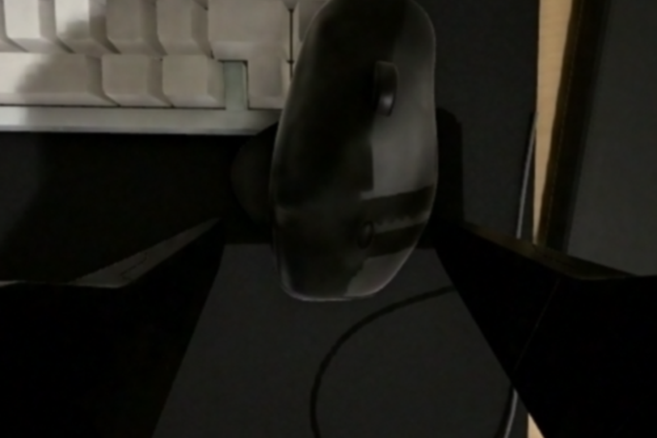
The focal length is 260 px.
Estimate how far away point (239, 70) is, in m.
0.110
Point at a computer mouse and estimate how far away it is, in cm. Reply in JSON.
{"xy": [357, 68], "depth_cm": 8.0}
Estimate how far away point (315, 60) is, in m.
0.081
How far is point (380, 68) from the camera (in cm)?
7.8
